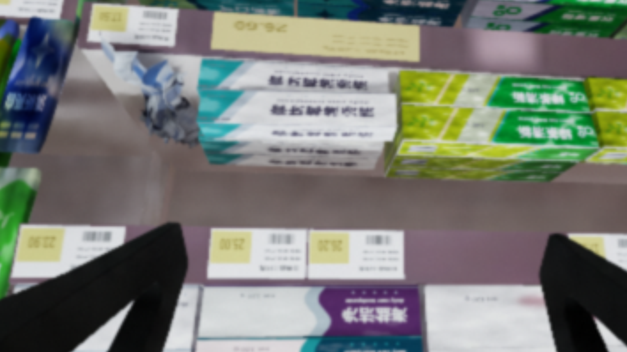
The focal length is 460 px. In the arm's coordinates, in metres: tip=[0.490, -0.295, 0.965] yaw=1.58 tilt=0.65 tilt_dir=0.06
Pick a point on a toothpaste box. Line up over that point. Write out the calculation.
Toothpaste box: pixel (326, 303)
Going straight down, the gripper lands: above the image
Error right in the image ≈ -0.032 m
Error up in the image ≈ -0.321 m
Image right, in the arm's axes = (cos(yaw), sin(yaw)) = (cos(1.58), sin(1.58)) = (-0.009, 1.000)
Image up, in the arm's axes = (-sin(yaw), cos(yaw)) = (-1.000, -0.009)
Move = error right · image right + error up · image up = -0.032 · (-0.009, 1.000) + (-0.321) · (-1.000, -0.009) = (0.321, -0.029) m
Goal = tip + move = (0.490, -0.295) + (0.321, -0.029) = (0.811, -0.324) m
Distance to move = √(0.321² + (-0.029)²) = 0.322 m
Lined up before the move (within 0.02 m)? 0.322 ≥ 0.02, so no
